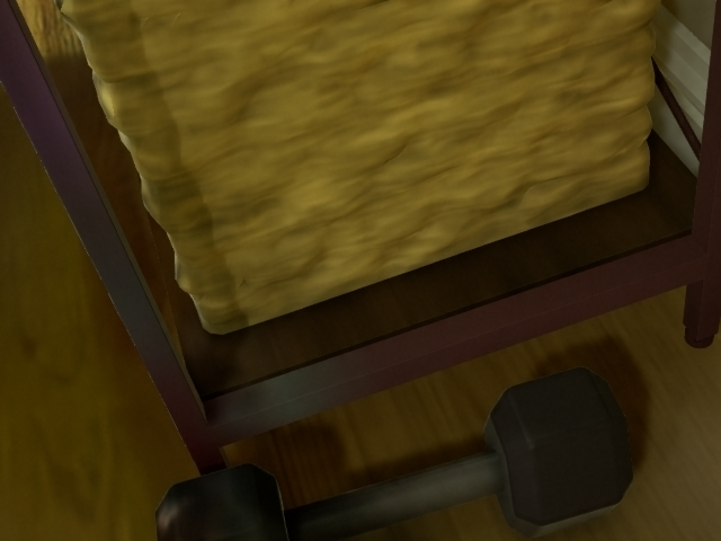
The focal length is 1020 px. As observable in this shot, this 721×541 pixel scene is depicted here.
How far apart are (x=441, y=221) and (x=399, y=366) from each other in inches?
3.46

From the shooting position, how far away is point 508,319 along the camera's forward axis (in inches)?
22.11

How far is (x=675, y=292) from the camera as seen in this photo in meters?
0.68

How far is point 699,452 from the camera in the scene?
0.59 m

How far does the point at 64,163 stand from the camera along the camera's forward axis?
0.41m

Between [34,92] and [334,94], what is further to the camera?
[334,94]

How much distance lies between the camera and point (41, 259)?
2.606 feet

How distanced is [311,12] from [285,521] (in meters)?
0.26

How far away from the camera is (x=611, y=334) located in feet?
2.16

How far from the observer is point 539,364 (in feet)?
2.13

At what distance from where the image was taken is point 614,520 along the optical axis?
1.863 ft

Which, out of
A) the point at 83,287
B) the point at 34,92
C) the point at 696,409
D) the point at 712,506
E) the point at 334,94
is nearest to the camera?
the point at 34,92

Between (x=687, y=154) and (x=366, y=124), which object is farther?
(x=687, y=154)

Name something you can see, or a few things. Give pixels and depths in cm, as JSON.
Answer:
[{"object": "dumbbell", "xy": [570, 460], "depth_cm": 52.1}]

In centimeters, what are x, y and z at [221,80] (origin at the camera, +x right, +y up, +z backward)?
(-6.5, 8.8, -47.1)

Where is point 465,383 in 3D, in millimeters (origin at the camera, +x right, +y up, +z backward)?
(67, -72, -649)

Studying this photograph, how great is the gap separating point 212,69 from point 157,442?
0.28m

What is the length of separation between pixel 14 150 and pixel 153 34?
1.648 ft
